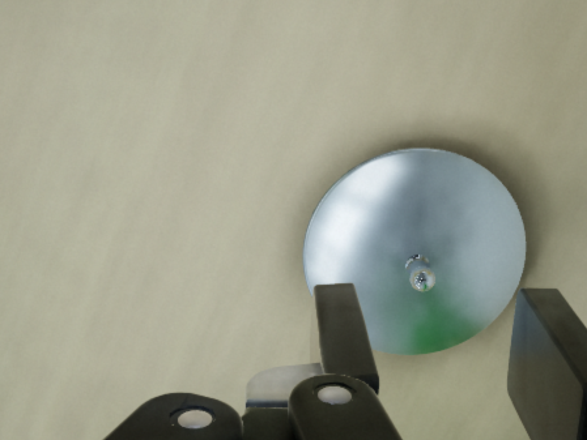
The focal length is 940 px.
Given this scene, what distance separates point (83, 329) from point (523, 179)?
0.365 feet

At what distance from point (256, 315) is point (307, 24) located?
2.80 inches

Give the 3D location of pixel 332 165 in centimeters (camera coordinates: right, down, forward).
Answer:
(0.9, -1.3, 21.7)

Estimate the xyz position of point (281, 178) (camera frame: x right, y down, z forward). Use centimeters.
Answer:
(-0.3, -1.0, 21.8)

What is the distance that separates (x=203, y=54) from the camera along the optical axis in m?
0.208

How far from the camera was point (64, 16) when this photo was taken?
0.205 m

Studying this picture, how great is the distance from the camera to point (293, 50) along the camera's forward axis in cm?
20.8

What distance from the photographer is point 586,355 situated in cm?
14.2

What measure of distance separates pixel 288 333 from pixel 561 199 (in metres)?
0.072

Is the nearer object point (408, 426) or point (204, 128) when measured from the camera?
point (204, 128)

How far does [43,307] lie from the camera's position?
228 millimetres

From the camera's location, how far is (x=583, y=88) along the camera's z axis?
21.3 cm

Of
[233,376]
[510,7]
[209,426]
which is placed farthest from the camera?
[233,376]

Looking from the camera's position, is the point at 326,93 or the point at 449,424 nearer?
the point at 326,93

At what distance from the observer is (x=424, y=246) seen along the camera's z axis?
209mm

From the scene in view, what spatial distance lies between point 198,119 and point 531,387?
0.096m

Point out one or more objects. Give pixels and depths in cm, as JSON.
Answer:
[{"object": "small silver lid", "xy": [436, 281], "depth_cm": 21.2}]

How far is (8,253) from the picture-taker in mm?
223
